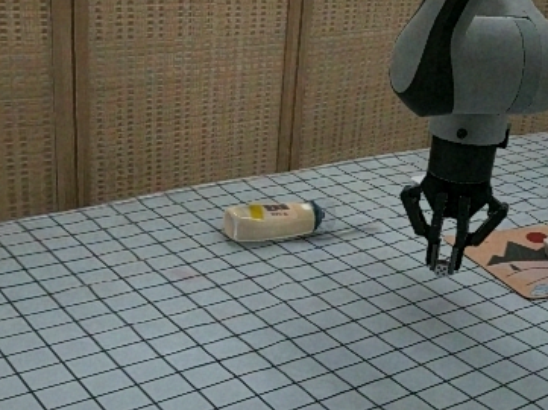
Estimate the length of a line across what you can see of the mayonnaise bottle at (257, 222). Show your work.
Physical size ≈ 12.7 cm
Edge pixels: (223, 222), (313, 222)
Size in pixels = 313 - 223 = 90 px
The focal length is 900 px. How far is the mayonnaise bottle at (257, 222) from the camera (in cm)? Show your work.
Depth = focal length × physical size / size in pixels = 900 × 12.7 / 90 = 127.0 cm
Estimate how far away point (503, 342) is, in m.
1.03
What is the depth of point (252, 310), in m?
1.06
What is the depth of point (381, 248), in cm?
125.7
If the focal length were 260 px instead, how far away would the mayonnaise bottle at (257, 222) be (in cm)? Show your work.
Depth = focal length × physical size / size in pixels = 260 × 12.7 / 90 = 36.7 cm
